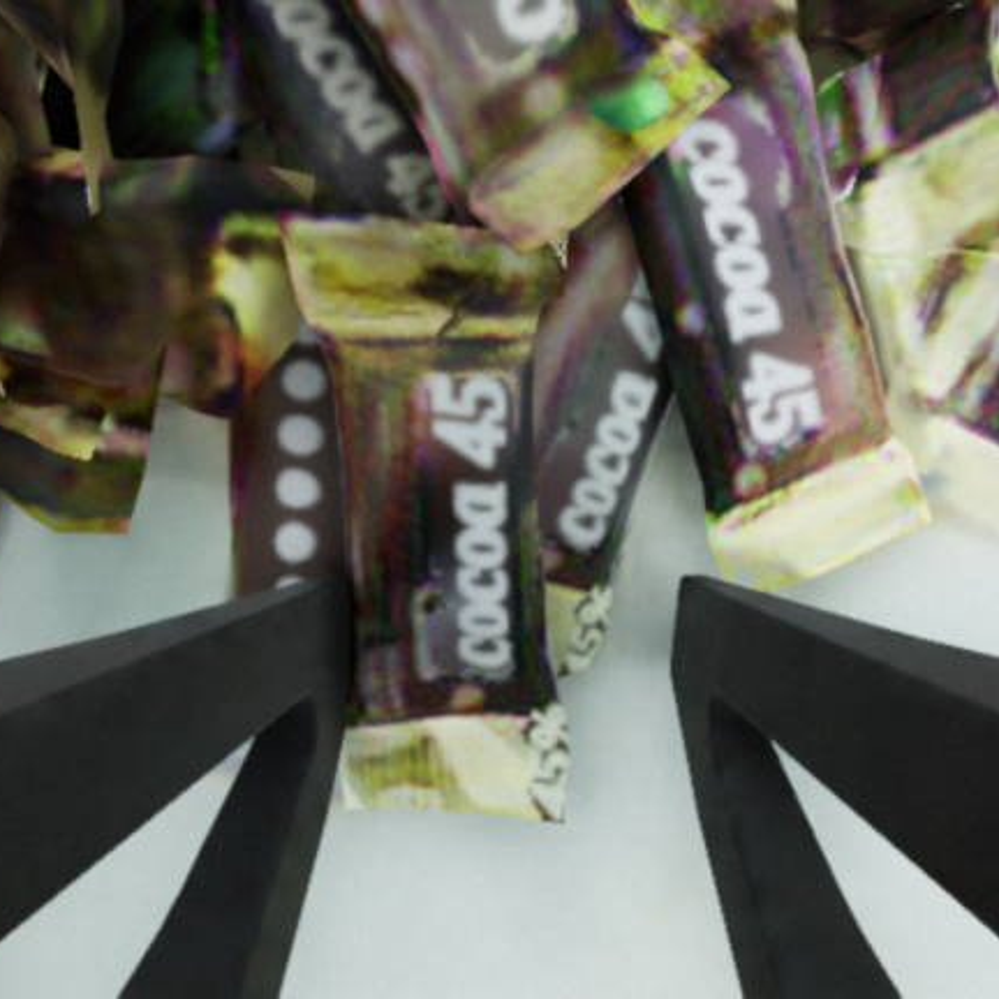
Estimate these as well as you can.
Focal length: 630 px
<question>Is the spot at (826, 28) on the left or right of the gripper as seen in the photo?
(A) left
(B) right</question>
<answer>B</answer>
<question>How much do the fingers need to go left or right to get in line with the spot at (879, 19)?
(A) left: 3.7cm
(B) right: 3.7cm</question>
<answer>B</answer>
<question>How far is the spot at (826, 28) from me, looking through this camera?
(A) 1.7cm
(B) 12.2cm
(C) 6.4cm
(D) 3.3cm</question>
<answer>C</answer>
